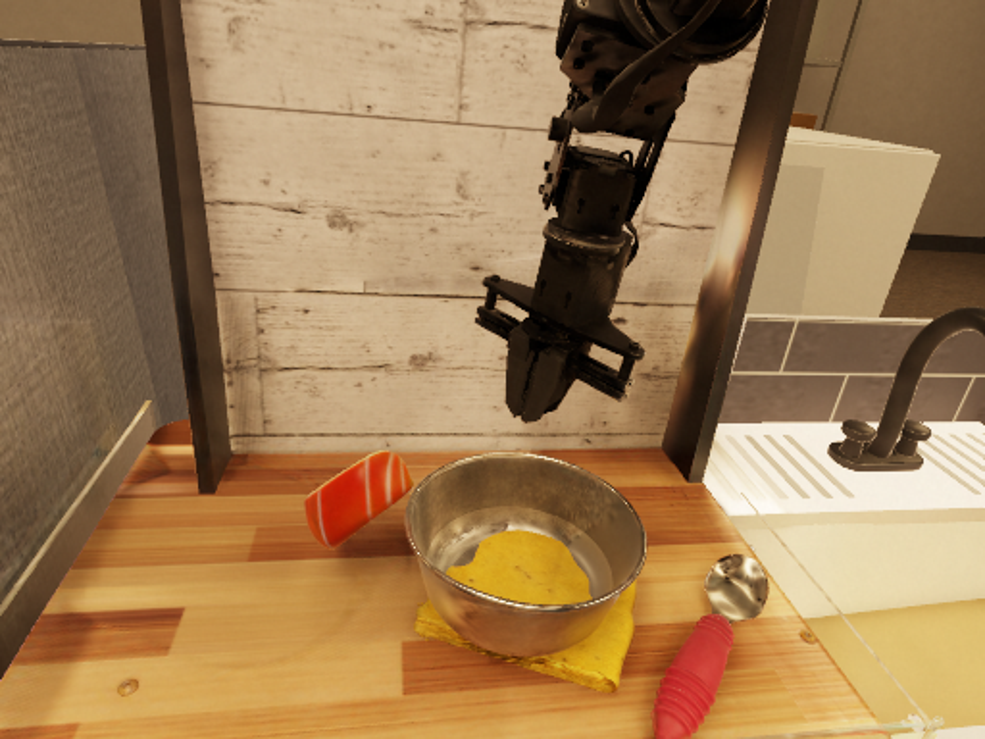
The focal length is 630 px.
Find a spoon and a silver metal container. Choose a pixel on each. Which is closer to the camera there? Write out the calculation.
Spoon: at (683, 701), depth: about 27.8 cm
Silver metal container: at (497, 493), depth: about 36.9 cm
Comparison: 27.8 < 36.9
Closer: spoon
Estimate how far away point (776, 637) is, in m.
0.331
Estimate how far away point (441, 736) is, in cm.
26.7
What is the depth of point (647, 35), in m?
0.199
